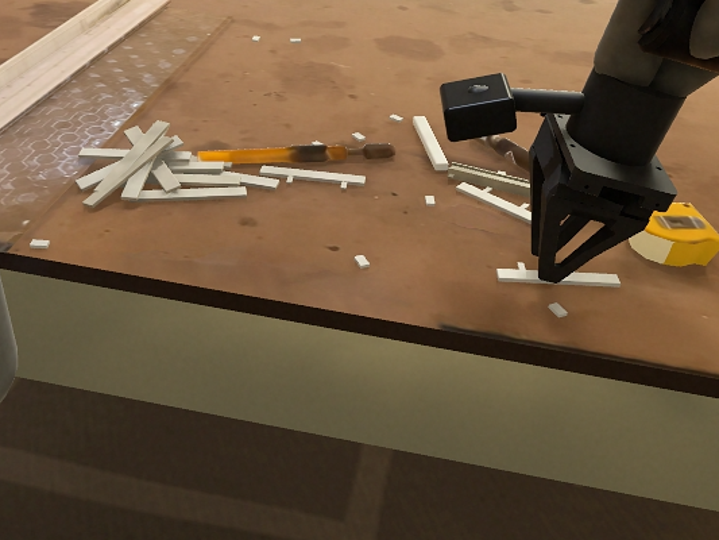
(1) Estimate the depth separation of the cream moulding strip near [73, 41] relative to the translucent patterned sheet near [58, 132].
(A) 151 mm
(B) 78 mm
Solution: (A) 151 mm
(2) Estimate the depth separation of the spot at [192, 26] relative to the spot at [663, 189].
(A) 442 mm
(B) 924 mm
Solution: (A) 442 mm
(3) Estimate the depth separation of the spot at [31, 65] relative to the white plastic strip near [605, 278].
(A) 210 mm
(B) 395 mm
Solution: (A) 210 mm
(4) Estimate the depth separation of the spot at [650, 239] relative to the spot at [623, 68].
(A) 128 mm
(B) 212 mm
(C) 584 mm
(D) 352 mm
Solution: (A) 128 mm
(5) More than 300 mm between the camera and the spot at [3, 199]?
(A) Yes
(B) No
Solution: (A) Yes
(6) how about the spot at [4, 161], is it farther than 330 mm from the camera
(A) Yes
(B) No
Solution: (A) Yes
